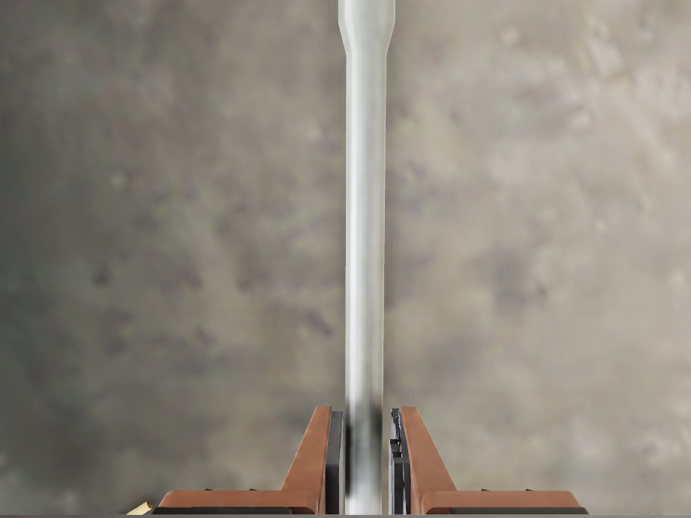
1. Find the distance between the surface at (172, 509) and the surface at (370, 281). I need it in m. Digits only.
0.077
2. Estimate depth: the surface at (410, 461). I need it in m. Digits only.
0.142
3. camera to the surface at (172, 509) distance pls
I need it in m. Digits only.
0.111
4. Distance of the surface at (383, 206) from the lens in m? Digits only.
0.169
5. Hey, which is nearer the camera, the surface at (369, 337) or the surface at (226, 494)?
surface at (226, 494)
6. At what distance from the camera does the surface at (372, 276) appear in m? Digits only.
0.169
7. What is the distance between the camera and the surface at (370, 281) in m? Digits only.
0.169
